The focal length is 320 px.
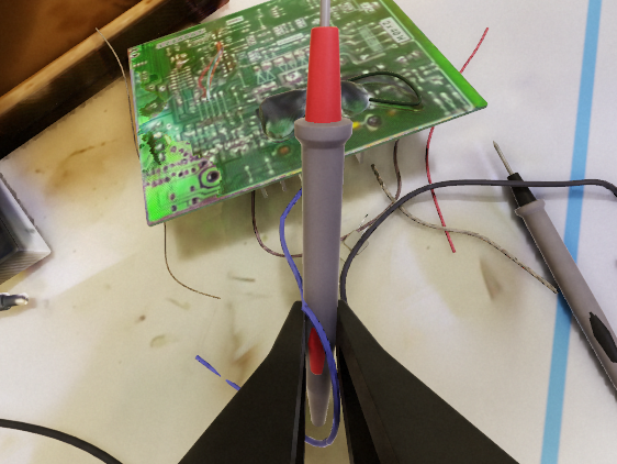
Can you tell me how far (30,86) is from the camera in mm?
183

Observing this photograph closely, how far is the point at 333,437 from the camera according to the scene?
0.099 m

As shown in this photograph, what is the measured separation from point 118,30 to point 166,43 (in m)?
0.027

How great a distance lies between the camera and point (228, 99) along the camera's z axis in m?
0.164

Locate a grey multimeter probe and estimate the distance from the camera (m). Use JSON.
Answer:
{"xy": [320, 244], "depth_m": 0.086}

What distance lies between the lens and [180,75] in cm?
17.8

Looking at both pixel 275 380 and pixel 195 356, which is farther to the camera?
pixel 195 356

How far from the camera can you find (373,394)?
0.197 feet

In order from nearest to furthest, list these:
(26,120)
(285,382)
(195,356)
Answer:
1. (285,382)
2. (195,356)
3. (26,120)

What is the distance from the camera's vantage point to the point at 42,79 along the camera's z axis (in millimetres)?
184

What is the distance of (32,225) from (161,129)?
10.1 cm

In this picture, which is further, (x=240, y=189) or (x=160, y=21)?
(x=160, y=21)

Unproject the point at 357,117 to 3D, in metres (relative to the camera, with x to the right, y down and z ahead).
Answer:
(0.022, -0.051, 0.147)

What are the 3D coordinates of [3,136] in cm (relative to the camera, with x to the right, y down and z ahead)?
(-18.4, -5.7, 19.2)

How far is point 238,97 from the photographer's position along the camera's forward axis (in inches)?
6.44

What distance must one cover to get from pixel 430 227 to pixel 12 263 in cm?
22.5

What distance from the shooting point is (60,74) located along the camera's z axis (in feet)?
0.604

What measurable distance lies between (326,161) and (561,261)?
154mm
